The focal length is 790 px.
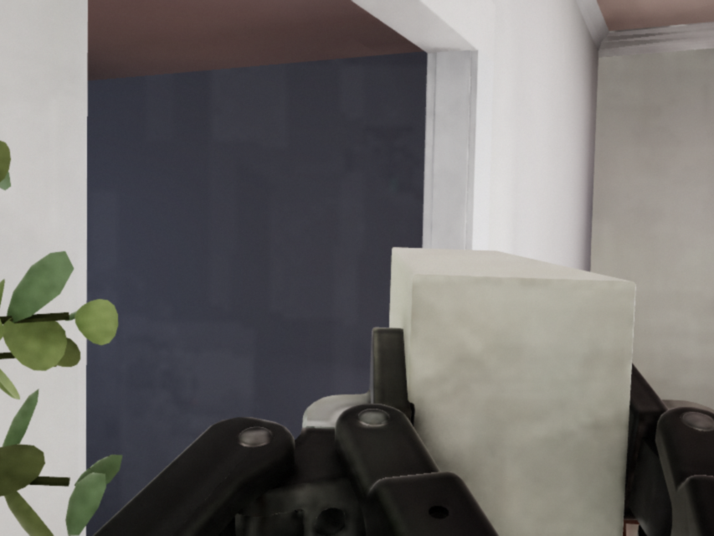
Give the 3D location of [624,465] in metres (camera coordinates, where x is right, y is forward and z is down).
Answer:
(0.046, 0.134, 0.034)

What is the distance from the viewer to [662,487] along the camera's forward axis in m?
0.125

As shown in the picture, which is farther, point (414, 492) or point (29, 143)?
point (29, 143)

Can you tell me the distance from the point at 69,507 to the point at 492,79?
1.413 metres

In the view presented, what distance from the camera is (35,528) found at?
0.468ft

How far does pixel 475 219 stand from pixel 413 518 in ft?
4.315

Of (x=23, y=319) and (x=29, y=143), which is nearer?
(x=23, y=319)

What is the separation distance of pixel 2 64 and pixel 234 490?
1.318 feet

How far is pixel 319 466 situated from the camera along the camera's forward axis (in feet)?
0.393

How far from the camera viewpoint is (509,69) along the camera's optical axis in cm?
164.7

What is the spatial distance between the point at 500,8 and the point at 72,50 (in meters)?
1.218

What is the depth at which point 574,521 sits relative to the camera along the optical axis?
0.441 ft

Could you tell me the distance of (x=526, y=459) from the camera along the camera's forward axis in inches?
5.27

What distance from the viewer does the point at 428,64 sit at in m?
1.395

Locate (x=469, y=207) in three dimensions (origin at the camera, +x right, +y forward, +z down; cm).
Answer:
(19.8, 137.7, -10.7)

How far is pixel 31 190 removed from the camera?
460 millimetres

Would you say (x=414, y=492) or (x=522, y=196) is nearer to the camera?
(x=414, y=492)
